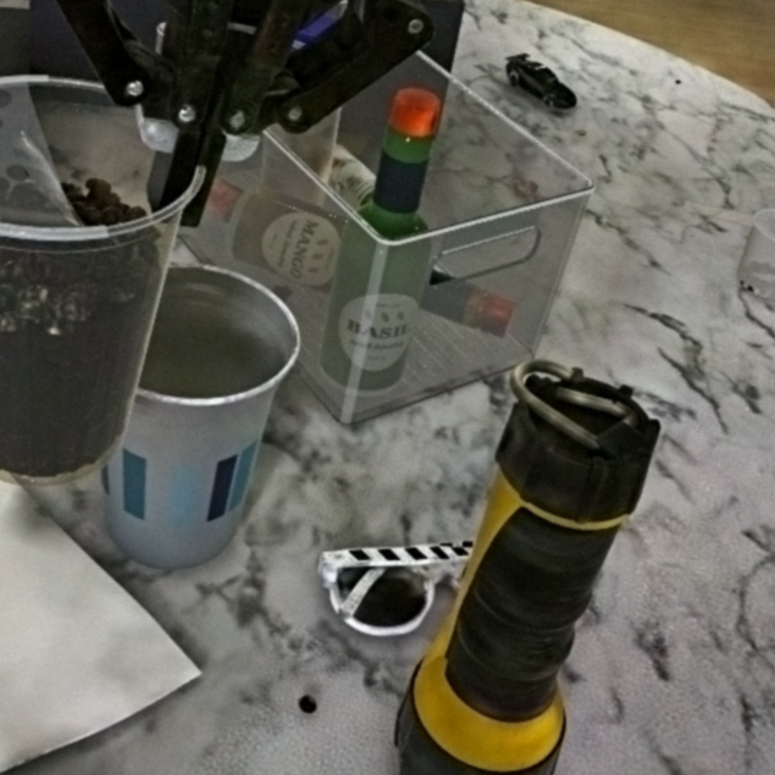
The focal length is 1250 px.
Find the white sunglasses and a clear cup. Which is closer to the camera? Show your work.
White sunglasses: at (369, 576), depth ≈ 58.3 cm
Clear cup: at (65, 209), depth ≈ 37.7 cm
Depths: 37.7 < 58.3
Closer: clear cup
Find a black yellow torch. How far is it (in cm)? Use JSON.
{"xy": [571, 466], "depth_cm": 40.0}
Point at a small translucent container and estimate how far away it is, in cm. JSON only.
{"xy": [772, 251], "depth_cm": 83.9}
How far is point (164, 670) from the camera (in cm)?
53.8
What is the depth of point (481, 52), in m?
1.125
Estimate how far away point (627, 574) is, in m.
0.631
